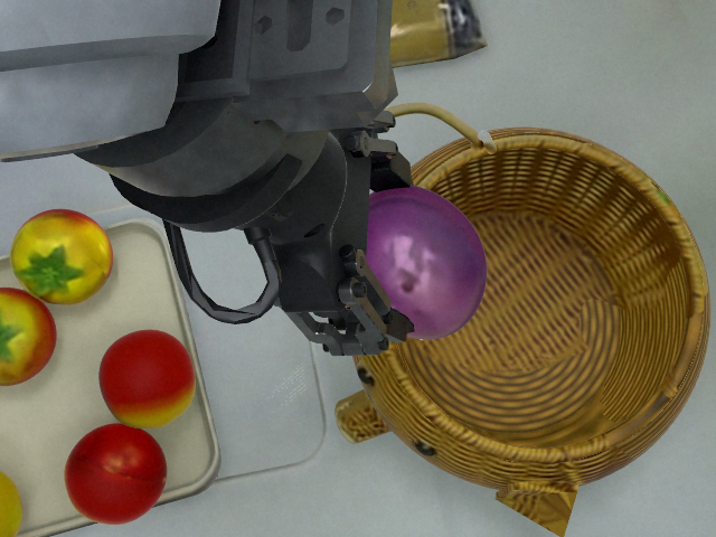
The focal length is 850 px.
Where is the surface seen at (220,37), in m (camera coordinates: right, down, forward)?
(-0.036, -0.061, 0.224)

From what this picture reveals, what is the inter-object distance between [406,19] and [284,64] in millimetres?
492

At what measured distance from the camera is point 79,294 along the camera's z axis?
0.633 meters

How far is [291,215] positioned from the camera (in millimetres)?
300

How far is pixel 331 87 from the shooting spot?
213 mm

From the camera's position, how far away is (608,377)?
635 millimetres

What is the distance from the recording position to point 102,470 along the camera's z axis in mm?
578

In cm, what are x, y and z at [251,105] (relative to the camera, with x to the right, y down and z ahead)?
(-2.8, -4.2, 22.1)

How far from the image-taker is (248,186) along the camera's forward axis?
0.873 feet

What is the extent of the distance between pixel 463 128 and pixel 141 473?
323 mm

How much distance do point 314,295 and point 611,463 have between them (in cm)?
27.4

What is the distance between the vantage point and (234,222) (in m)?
0.273

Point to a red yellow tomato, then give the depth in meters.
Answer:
(144, 359), 0.588 meters

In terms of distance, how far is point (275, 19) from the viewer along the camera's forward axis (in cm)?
22.1

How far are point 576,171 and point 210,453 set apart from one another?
0.345m

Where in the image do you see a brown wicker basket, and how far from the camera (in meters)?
[531, 426], 0.633 meters

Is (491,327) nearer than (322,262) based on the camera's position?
No

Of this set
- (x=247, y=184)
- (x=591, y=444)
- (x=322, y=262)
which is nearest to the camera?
(x=247, y=184)

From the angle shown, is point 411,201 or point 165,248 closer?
point 411,201
